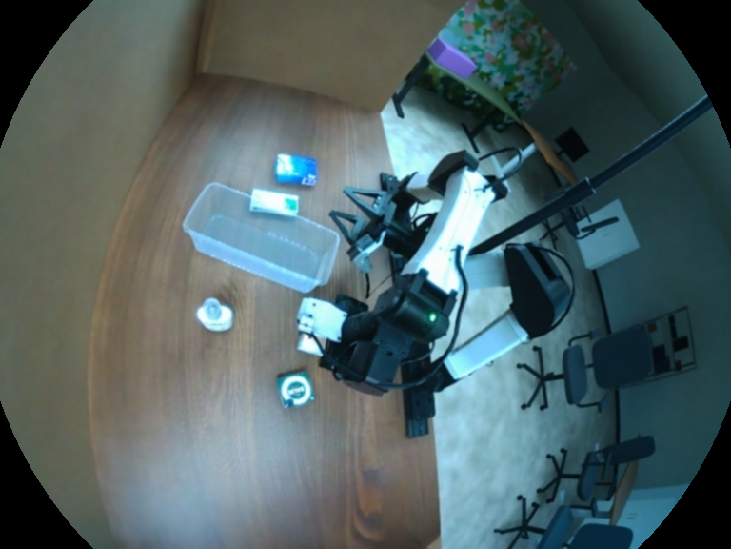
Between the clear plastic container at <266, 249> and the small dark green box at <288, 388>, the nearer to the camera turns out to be the small dark green box.
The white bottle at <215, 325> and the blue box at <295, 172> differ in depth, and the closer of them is the white bottle.
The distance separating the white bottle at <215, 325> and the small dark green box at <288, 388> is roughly 19 cm.
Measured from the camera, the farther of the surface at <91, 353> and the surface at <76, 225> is the surface at <91, 353>.
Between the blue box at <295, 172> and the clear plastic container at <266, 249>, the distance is 23 cm.
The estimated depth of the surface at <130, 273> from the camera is 42 cm.
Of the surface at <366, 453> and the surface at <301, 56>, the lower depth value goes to the surface at <366, 453>.
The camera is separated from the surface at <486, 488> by 139 cm.
